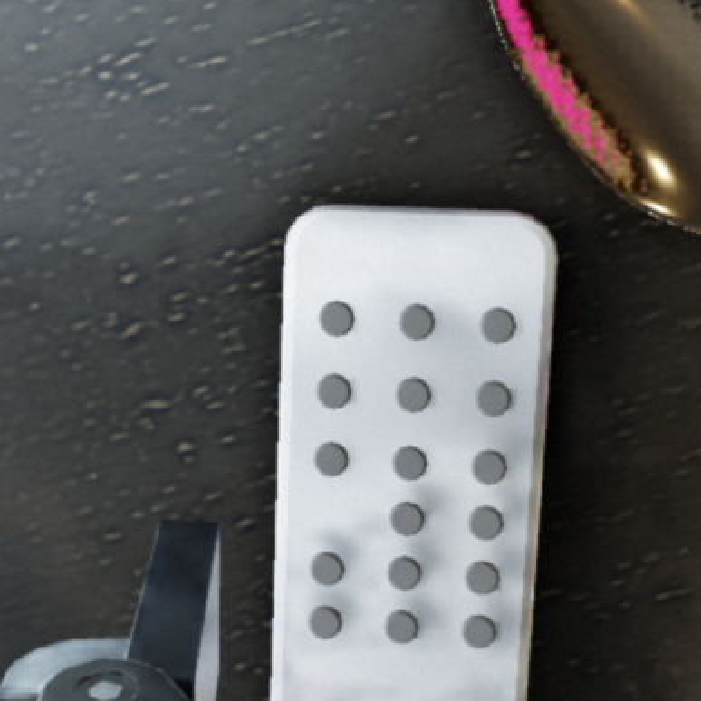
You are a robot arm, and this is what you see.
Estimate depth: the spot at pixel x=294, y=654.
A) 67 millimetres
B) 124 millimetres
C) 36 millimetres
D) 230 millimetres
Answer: D
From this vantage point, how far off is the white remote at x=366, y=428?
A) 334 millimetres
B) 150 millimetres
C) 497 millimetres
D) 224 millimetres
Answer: D
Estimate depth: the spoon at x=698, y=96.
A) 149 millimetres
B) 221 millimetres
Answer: B
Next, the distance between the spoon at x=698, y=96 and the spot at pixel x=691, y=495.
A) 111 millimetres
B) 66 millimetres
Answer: B
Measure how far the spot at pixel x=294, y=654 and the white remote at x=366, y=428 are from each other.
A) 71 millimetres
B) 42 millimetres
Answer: B
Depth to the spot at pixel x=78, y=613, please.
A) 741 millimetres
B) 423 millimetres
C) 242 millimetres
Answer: C
